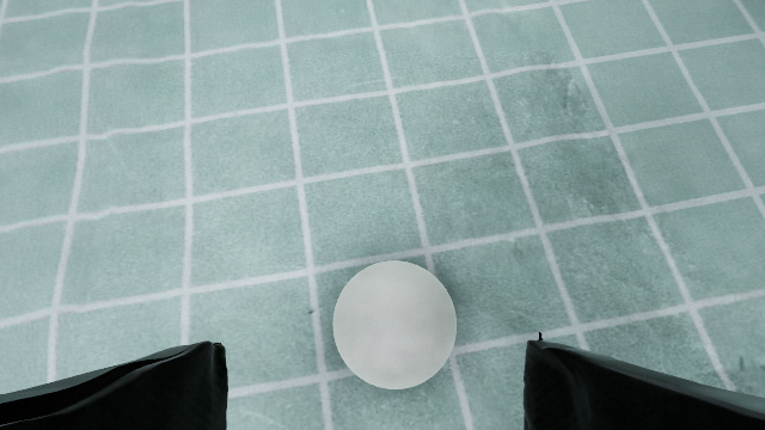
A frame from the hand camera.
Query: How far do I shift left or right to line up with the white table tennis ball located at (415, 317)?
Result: Right 0.4 inches.
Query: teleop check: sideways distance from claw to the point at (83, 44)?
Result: Left 5.9 inches.
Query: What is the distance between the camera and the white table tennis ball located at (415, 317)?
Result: 4.2 inches.
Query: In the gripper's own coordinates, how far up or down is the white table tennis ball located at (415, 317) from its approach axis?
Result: Up 0.3 inches.
